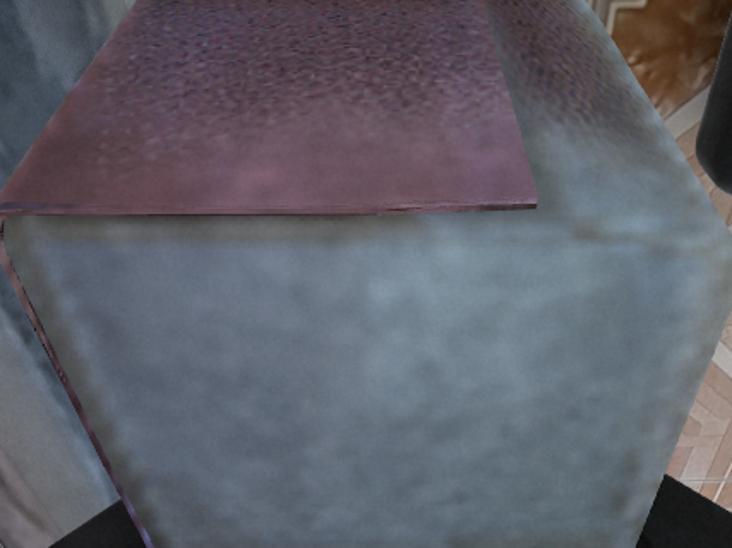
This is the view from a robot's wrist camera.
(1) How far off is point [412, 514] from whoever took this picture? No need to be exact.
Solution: About 6 centimeters.
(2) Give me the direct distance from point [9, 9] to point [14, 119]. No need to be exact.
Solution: Approximately 5 centimeters.
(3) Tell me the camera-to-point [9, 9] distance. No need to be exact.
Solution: The depth is 31 centimeters.
